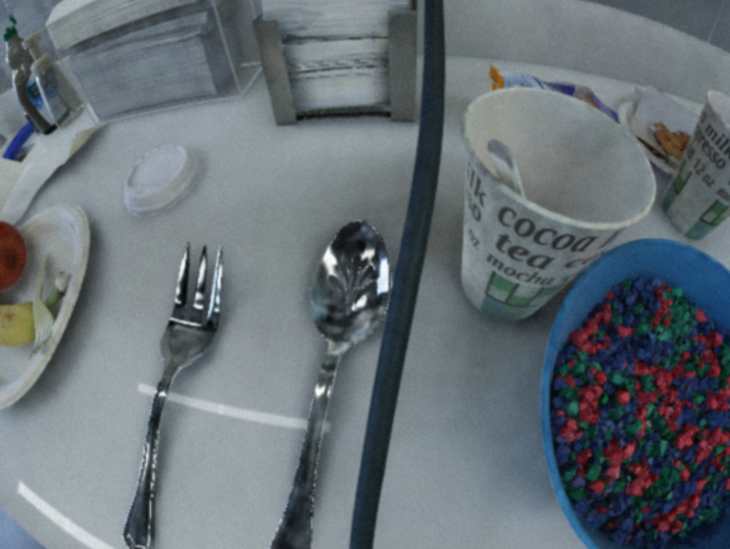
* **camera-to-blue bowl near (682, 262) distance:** 146 mm
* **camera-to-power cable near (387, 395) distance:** 104 mm
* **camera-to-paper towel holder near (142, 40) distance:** 285 mm
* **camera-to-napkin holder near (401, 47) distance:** 241 mm
